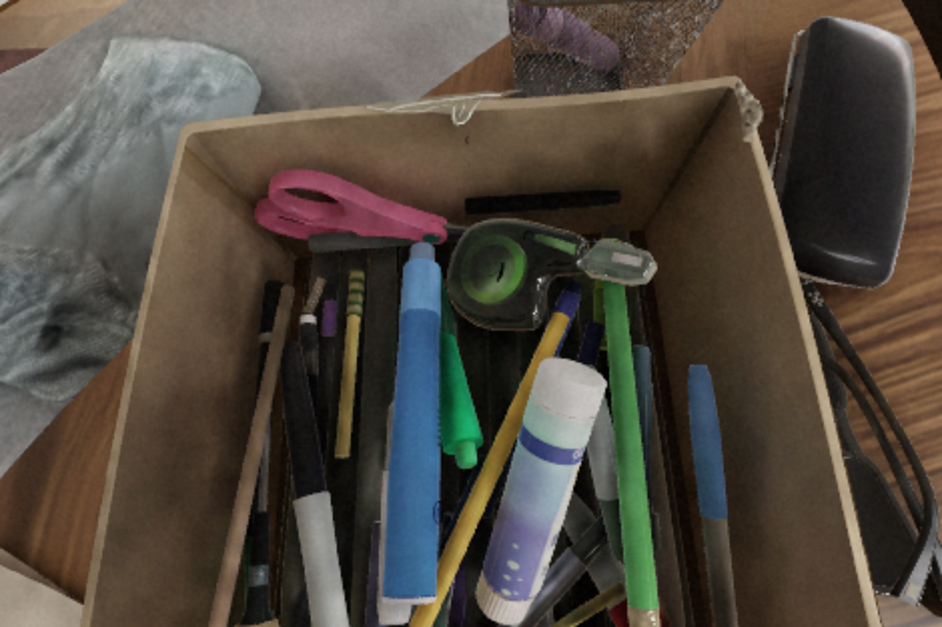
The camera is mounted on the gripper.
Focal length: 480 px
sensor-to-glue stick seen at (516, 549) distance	6.2 inches
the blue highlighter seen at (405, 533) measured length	5.1 inches
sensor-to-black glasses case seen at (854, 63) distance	9.9 inches
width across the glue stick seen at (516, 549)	0.8 inches
